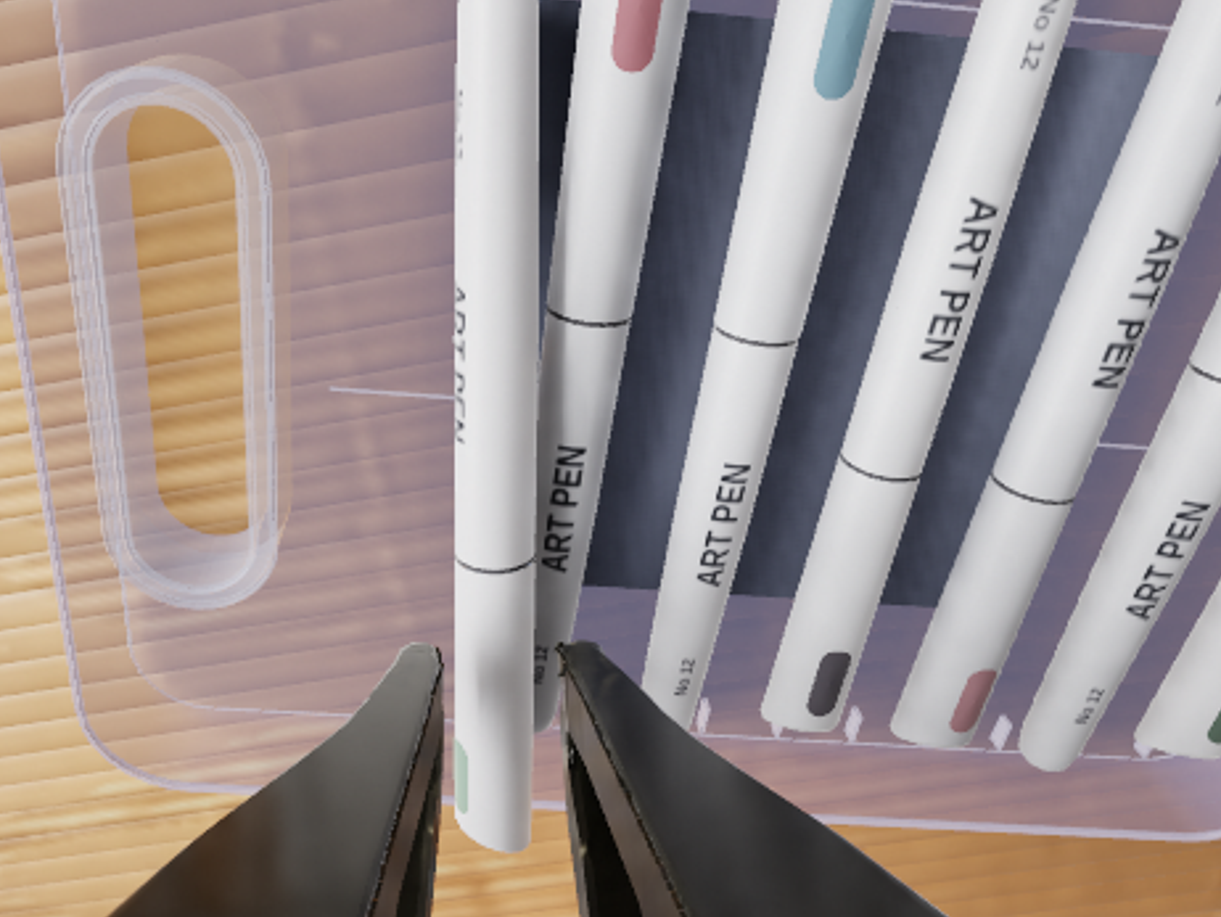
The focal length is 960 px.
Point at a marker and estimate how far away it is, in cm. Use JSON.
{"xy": [506, 48], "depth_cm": 11.2}
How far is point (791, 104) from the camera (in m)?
0.116
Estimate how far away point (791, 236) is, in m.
0.123
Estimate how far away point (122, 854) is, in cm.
20.0
